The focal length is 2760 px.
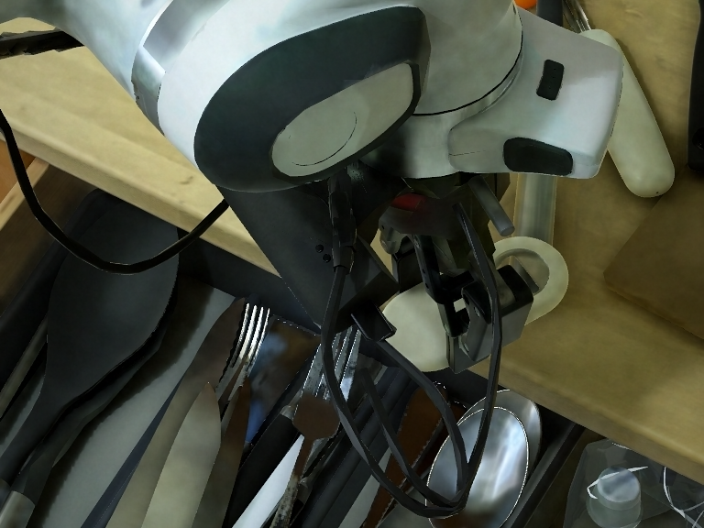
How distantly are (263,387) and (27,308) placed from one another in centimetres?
15.2

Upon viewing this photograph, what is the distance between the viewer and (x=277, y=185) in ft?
3.75

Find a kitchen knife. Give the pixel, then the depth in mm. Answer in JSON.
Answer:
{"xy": [225, 469], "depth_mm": 1600}

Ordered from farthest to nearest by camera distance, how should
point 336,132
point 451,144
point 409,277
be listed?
1. point 409,277
2. point 451,144
3. point 336,132

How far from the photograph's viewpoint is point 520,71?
1225mm

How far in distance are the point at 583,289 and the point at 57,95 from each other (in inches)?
12.69

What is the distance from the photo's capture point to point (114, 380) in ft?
5.41

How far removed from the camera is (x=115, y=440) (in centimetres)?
164.0

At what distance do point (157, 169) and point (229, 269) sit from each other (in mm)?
169

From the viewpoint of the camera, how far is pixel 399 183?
123.9 cm

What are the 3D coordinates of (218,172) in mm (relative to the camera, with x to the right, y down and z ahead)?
(-55, -37, 1133)

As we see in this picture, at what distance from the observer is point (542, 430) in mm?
1589

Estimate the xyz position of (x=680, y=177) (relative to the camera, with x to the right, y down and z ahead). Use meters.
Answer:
(0.176, -0.046, 1.482)

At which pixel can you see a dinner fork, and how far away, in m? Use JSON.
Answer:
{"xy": [315, 418], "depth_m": 1.618}

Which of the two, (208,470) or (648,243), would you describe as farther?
(208,470)

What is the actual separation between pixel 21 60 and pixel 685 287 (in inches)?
15.86

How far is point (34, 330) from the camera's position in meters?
1.67

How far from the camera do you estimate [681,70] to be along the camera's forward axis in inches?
59.97

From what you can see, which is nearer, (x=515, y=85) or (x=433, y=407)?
(x=515, y=85)
